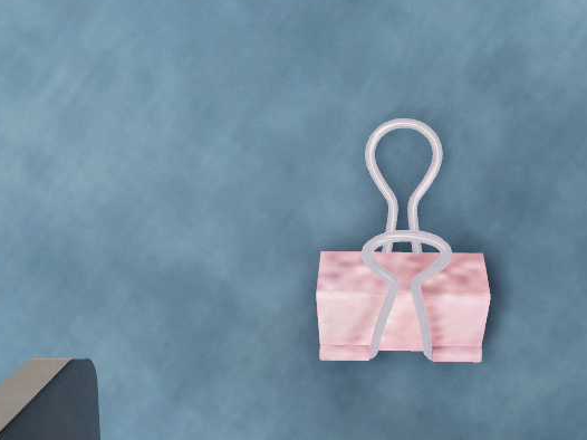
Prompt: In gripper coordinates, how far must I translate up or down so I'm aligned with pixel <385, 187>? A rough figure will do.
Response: 0.02 m up

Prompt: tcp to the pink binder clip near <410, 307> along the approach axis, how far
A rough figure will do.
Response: 0.05 m

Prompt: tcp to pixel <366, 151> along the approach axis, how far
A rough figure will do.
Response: 0.06 m

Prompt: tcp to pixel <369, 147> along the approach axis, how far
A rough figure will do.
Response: 0.06 m

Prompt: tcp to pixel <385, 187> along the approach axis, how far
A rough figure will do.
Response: 0.06 m

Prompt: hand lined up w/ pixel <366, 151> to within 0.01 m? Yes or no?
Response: no

